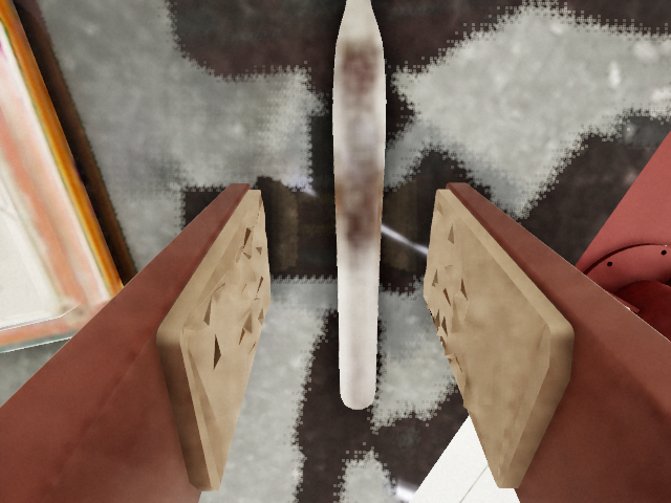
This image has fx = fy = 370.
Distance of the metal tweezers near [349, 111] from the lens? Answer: Approximately 64 mm
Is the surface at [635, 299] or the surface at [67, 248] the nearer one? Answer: The surface at [67, 248]
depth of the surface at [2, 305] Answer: Approximately 69 mm
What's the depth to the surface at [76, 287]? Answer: Approximately 74 mm
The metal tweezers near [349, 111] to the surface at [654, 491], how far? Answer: Approximately 59 mm
